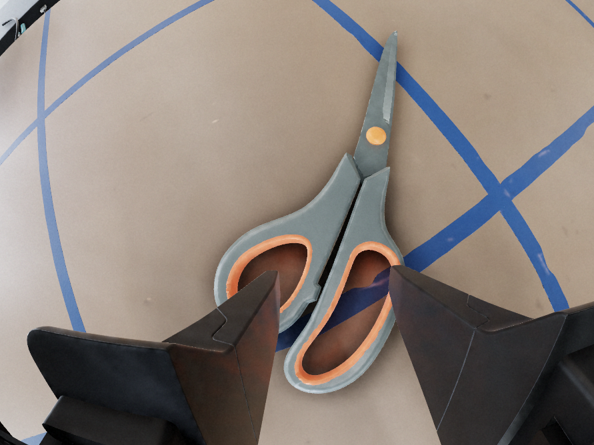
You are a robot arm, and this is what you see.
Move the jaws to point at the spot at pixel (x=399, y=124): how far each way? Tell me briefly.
The offset is 4.0 cm to the right and 5.4 cm up.
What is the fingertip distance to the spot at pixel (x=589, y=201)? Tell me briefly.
16.6 cm.
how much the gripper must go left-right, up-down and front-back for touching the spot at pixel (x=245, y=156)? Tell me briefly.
4.1 cm to the left, 3.6 cm up and 6.7 cm forward from the fingertips.
